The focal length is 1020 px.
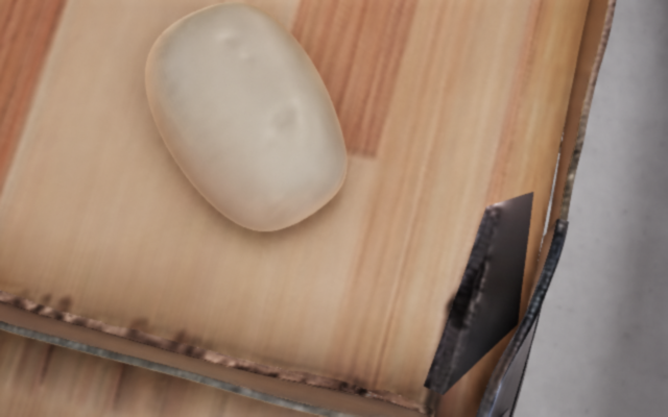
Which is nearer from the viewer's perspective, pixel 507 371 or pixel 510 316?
pixel 507 371

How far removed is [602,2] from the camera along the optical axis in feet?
0.830

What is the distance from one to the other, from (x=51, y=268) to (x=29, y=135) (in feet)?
0.116

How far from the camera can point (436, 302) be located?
0.825 ft

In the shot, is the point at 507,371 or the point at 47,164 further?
the point at 47,164

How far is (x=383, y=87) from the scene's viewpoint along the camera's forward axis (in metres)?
0.264

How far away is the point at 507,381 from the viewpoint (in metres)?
0.231

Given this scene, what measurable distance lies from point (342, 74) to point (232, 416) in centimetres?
9.1

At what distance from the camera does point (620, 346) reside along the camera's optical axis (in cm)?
78.2

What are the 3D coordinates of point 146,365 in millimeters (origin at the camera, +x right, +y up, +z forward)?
(-41, -34, 223)

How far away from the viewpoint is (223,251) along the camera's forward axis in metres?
0.253

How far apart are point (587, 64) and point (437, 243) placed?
0.058 m

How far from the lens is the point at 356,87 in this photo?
0.264 meters

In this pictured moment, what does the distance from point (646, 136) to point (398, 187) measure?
0.615 meters

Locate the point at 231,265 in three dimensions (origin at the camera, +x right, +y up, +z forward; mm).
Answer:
(-25, -14, 252)

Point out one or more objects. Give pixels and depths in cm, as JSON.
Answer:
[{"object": "cardboard fence", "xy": [241, 383], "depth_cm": 22.7}, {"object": "beige potato", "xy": [220, 118], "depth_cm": 22.1}]

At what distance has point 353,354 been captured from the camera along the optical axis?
0.813 feet
